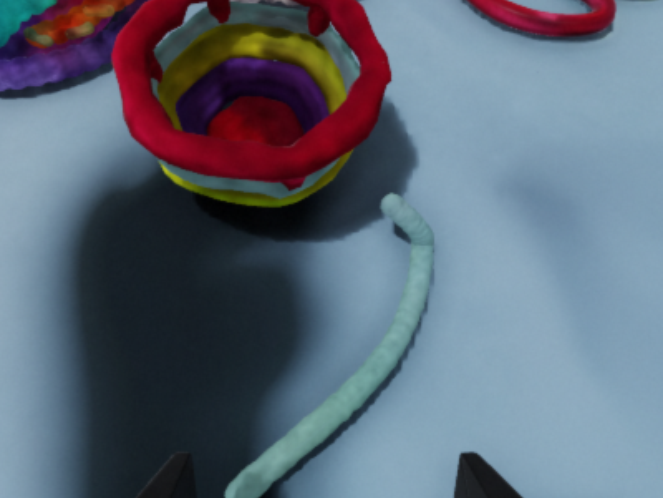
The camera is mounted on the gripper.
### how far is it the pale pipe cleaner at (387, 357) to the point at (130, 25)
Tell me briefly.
Approximately 11.1 cm.

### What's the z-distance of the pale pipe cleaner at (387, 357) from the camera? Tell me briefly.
Its depth is about 15.1 cm.

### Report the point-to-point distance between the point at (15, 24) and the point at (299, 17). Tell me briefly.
Around 9.8 cm.

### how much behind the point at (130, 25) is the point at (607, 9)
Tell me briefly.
My estimate is 7.3 cm.

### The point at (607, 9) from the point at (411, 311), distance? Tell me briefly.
The distance is about 15.4 cm.

